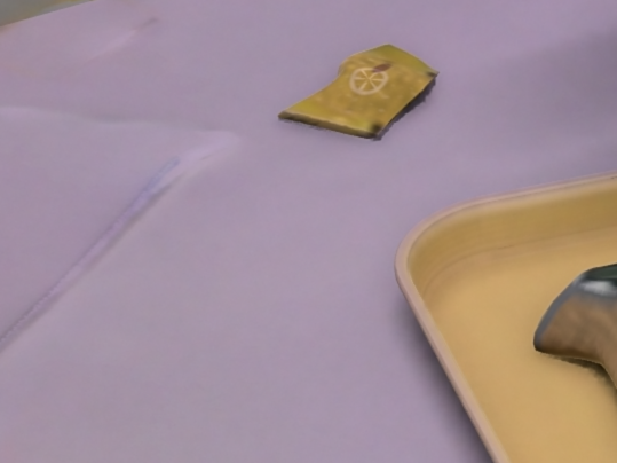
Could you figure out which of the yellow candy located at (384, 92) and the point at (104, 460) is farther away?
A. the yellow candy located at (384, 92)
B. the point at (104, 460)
A
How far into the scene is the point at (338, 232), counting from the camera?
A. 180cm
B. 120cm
B
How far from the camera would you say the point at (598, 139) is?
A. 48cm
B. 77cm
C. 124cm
C
